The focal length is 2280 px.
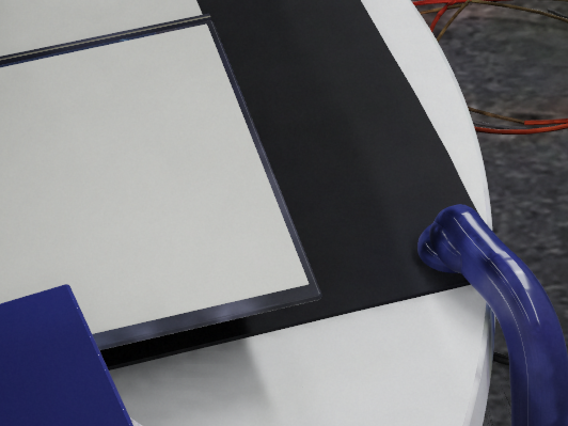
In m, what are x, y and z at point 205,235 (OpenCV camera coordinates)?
(-0.032, 0.009, 0.923)

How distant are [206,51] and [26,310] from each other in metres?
0.22

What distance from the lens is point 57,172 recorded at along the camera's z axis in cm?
96.6

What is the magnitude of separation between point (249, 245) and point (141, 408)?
0.257 feet

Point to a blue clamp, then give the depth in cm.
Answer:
[531, 403], 92.2 cm

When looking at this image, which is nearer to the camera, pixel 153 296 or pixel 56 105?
pixel 153 296

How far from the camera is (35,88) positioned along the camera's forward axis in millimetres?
1017

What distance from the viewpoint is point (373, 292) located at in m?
0.95

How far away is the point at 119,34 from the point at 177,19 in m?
0.03

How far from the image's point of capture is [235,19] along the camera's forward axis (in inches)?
45.09

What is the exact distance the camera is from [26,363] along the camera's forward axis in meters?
0.82

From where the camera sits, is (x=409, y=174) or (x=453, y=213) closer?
(x=453, y=213)

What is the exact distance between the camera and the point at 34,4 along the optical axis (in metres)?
1.09

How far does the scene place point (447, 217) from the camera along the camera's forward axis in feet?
3.12

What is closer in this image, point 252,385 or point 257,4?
point 252,385

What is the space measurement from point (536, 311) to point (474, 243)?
41 millimetres

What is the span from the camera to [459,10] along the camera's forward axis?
255.9 centimetres

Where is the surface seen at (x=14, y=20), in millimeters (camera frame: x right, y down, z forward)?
(-127, -91, 1075)
